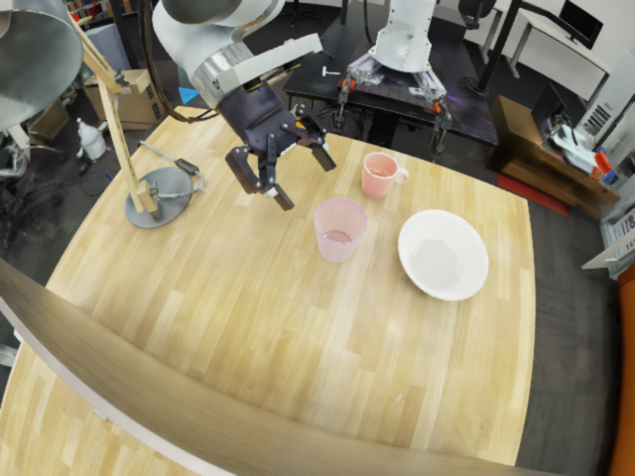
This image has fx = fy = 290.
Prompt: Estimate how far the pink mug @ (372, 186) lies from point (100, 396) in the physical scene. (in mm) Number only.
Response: 472

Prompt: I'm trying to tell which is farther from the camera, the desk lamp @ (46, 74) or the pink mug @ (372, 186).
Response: pink mug

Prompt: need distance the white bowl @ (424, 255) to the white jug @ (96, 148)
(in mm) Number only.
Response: 2028

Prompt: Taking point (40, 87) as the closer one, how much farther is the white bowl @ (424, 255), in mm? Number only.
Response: 307

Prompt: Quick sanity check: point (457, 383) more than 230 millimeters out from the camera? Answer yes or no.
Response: Yes.

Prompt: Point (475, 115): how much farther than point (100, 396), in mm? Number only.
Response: 604

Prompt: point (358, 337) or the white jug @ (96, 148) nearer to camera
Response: point (358, 337)

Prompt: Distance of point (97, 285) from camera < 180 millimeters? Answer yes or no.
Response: No.

